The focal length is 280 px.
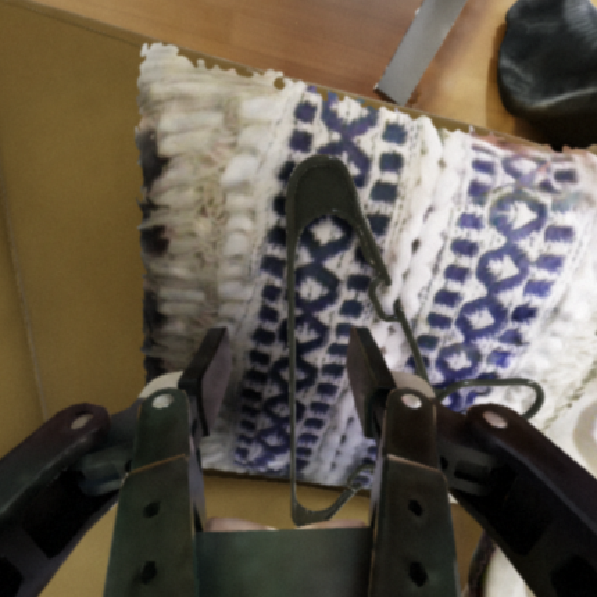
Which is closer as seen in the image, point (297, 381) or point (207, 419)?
point (207, 419)

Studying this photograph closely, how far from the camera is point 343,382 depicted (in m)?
0.26

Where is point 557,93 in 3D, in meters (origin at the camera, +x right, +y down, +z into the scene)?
(0.506, -0.401, 0.587)

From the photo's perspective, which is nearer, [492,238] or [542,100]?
[492,238]

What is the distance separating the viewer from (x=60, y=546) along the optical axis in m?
0.06

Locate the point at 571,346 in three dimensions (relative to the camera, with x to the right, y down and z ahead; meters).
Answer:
(0.238, 0.043, 0.253)

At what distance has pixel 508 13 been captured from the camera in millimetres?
619

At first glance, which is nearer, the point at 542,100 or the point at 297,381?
the point at 297,381

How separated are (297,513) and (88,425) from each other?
35.6 cm

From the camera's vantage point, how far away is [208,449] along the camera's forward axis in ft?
0.98

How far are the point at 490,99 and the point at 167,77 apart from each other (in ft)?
2.63

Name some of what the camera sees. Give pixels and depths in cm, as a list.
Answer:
- dark clothes hanger (329, 177): 19.1 cm

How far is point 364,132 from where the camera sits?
0.686 feet

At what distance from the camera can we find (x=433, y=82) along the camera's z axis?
2.249 ft

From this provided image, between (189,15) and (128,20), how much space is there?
13.7 cm

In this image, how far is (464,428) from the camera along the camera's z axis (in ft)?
0.24

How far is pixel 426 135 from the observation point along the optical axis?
21.6cm

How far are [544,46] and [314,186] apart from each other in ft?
2.50
